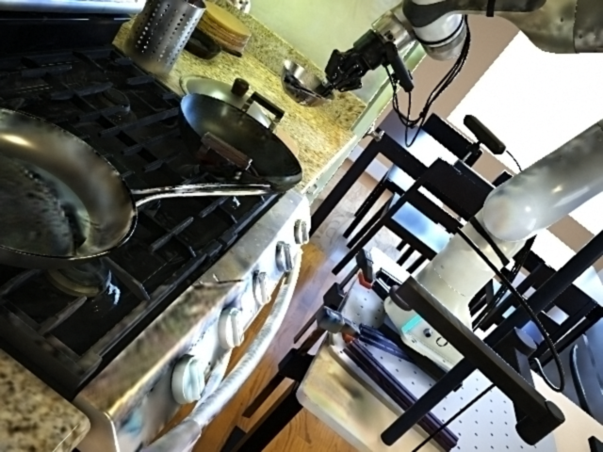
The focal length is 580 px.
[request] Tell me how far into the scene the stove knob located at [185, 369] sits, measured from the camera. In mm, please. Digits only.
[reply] 673
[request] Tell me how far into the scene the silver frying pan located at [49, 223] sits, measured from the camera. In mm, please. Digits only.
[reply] 690
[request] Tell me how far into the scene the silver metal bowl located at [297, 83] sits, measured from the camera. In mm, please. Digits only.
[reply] 1192
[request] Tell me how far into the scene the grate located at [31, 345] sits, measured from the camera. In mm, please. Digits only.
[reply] 574
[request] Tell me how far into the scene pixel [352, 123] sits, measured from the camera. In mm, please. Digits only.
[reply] 1934
